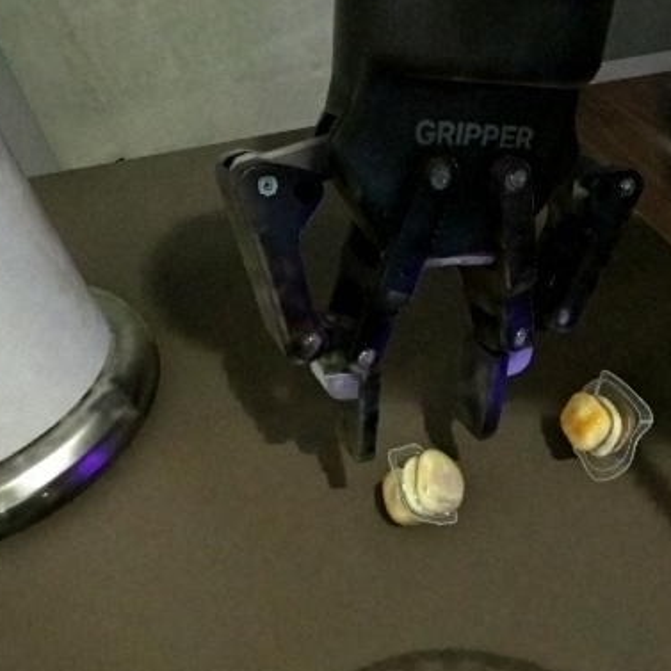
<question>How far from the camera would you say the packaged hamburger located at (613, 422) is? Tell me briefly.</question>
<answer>Roughly 228mm.</answer>
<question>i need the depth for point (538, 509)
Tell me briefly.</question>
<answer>238mm, roughly.</answer>
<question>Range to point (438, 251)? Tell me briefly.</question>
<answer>Roughly 177mm.</answer>
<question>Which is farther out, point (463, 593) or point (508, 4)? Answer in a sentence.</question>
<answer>It's point (463, 593).</answer>
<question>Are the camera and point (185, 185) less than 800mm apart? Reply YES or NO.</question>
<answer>YES</answer>
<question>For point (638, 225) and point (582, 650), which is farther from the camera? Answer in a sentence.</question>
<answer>That's point (638, 225).</answer>
